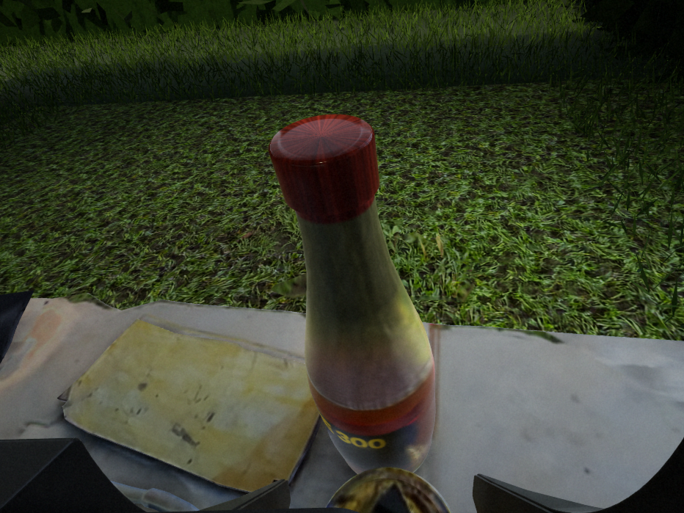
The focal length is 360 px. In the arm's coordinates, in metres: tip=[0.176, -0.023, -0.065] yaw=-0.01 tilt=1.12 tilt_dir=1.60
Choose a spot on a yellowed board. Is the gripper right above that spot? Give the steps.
Yellowed board: at (216, 420)
Spot straight below the gripper: (383, 491)
Offset right in the picture ~ -0.123 m
Offset up in the picture ~ 0.067 m
Picture right, in the arm's axes = (cos(yaw), sin(yaw)) = (cos(-0.01), sin(-0.01)) = (1.000, -0.010)
Picture up, in the arm's axes = (-sin(yaw), cos(yaw)) = (0.010, 1.000)
Move = offset right * picture right + offset up * picture up = -0.123 * (1.000, -0.010) + 0.067 * (0.010, 1.000) = (-0.122, 0.068) m
New position = tip + move = (0.176, -0.023) + (-0.122, 0.068) = (0.054, 0.045) m
Length of the move = sqrt((-0.122)**2 + 0.068**2) = 0.140 m
Lined up (within 0.02 m)? 0.140 >= 0.02, so no
